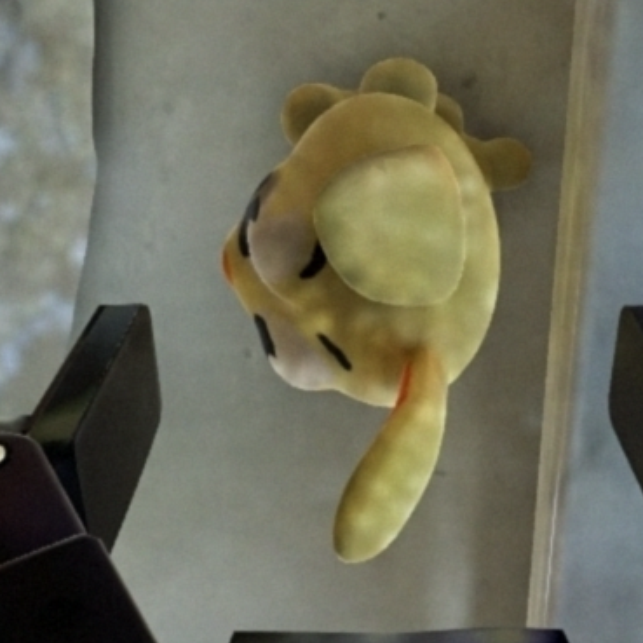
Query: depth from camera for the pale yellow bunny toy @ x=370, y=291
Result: The pale yellow bunny toy @ x=370, y=291 sits about 4.3 in away.
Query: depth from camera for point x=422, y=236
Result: Point x=422, y=236 sits about 4.4 in away.
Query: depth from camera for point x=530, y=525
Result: Point x=530, y=525 sits about 11.3 in away.
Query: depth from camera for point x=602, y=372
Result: Point x=602, y=372 sits about 7.0 in away.
